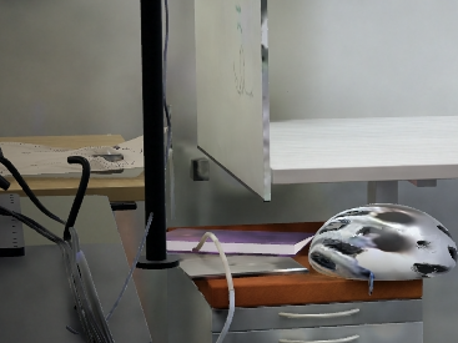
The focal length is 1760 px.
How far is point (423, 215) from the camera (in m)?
3.157
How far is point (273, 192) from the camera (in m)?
4.037
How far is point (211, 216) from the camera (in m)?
4.015
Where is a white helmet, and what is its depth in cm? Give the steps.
Location: (340, 241)
Edges: (311, 265), (445, 227)
Apparent size = sqrt((445 - 311)^2 + (265 - 227)^2) = 139 px
Actual size: about 25.1 cm
Depth = focal length * actual size / apparent size = 1760 * 25.1 / 139 = 317.8 cm
